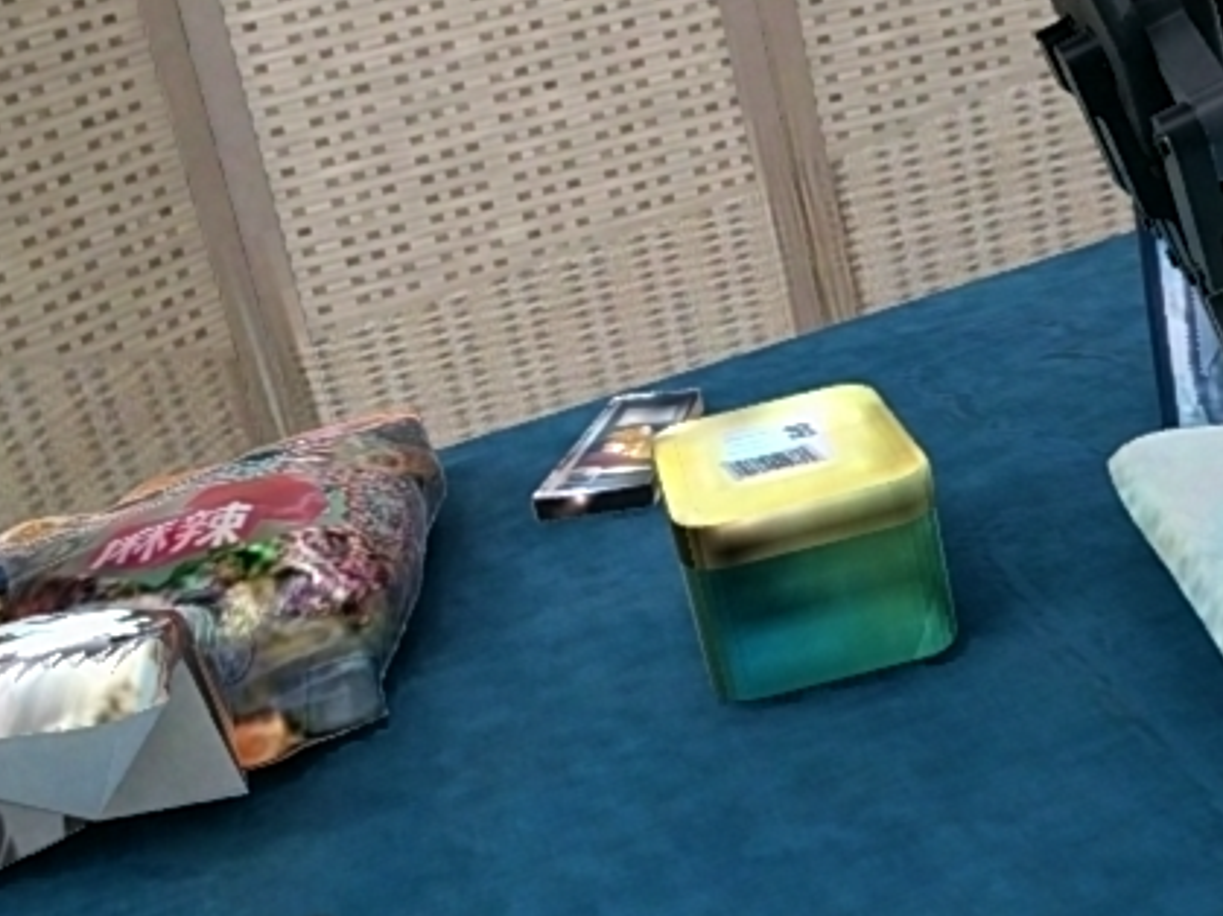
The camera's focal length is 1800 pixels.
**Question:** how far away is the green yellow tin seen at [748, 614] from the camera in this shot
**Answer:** 489 mm.

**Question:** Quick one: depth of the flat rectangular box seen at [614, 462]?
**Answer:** 661 mm.

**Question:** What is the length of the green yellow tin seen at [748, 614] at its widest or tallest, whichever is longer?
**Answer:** 71 mm.

